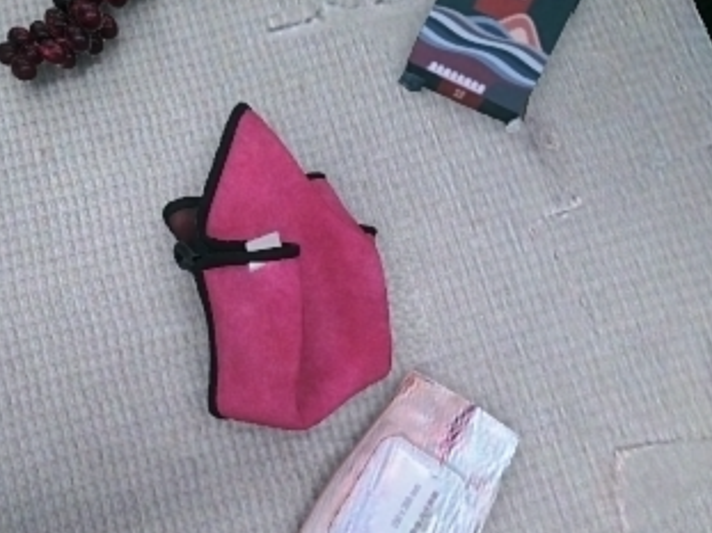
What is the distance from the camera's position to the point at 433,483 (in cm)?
29.3

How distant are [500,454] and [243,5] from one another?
1.308 feet

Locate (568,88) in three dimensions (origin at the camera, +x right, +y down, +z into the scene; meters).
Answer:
(0.155, -0.132, 0.423)

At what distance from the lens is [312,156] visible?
368mm

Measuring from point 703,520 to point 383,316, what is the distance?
0.27 m

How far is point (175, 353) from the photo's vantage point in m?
0.30

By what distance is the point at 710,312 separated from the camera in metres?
0.39

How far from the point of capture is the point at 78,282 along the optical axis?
30.5 cm

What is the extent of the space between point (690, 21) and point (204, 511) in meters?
0.54

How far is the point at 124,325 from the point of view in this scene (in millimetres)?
303

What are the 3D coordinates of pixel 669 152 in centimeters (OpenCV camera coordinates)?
(23.0, -7.8, 42.2)

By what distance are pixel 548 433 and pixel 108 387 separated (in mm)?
320

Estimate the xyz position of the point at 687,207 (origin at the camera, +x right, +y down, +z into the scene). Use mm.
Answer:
(240, -35, 410)

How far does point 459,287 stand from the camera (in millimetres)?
359

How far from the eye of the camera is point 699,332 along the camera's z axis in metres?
0.38

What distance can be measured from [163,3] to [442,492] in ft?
1.42

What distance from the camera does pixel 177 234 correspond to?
0.970 ft
